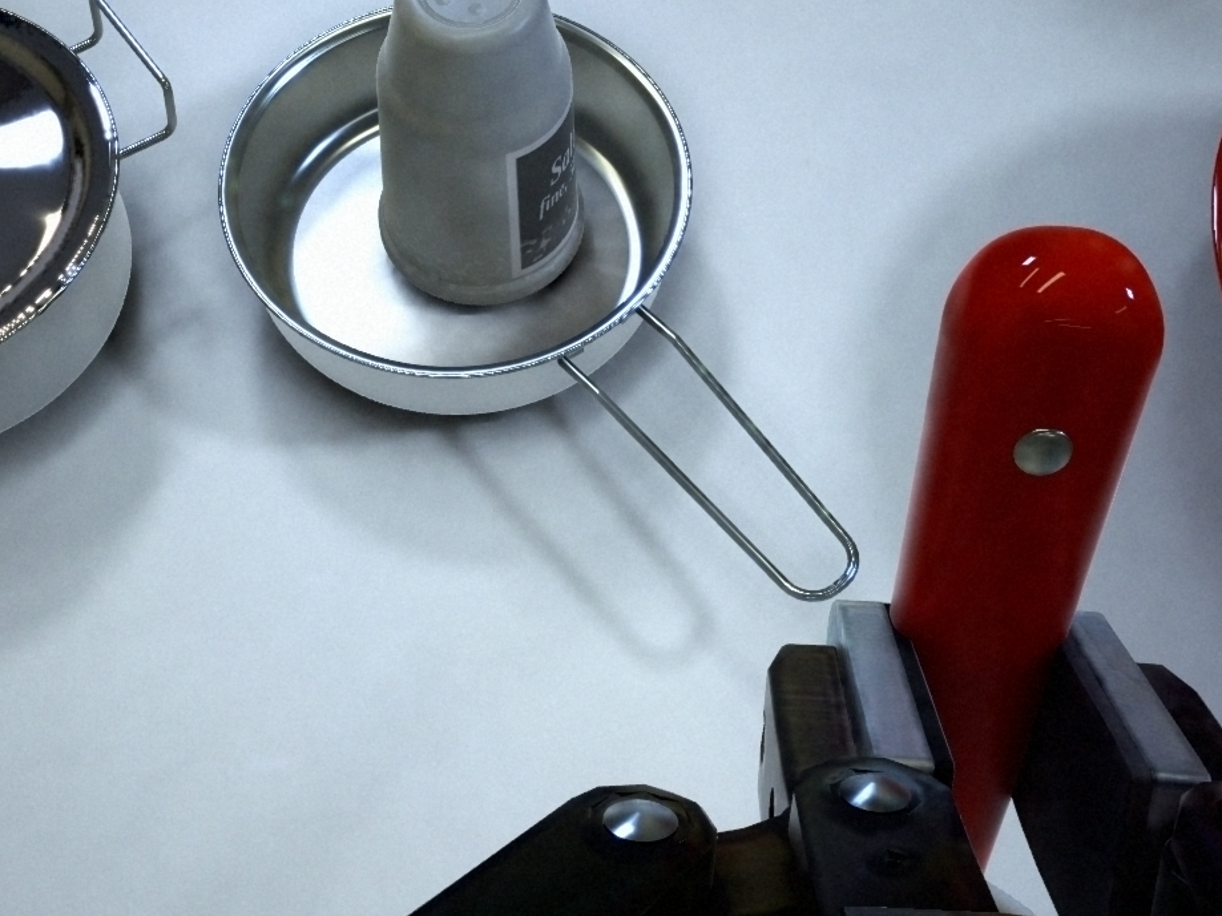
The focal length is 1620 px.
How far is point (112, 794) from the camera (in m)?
0.305
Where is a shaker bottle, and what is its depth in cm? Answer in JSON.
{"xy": [460, 116], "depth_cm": 30.6}
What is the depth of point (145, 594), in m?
0.324
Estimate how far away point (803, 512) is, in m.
0.334
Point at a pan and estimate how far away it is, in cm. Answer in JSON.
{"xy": [314, 210], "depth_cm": 36.6}
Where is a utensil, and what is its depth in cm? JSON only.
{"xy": [1005, 471], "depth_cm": 13.8}
